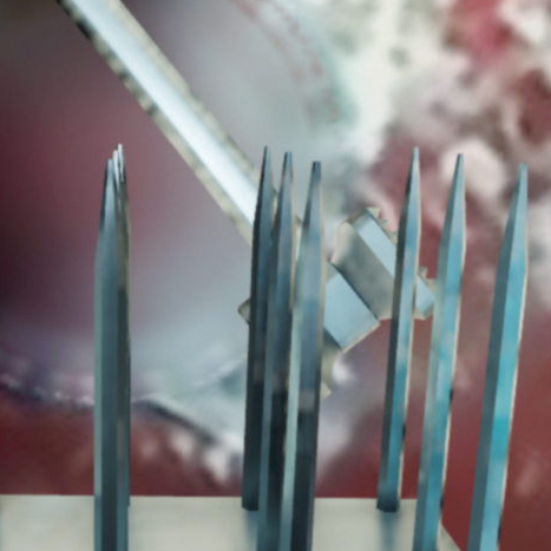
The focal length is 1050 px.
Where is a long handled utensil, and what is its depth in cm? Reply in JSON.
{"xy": [106, 14], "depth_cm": 38.5}
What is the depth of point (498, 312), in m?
0.060
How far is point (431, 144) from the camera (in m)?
0.407
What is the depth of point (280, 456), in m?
0.075
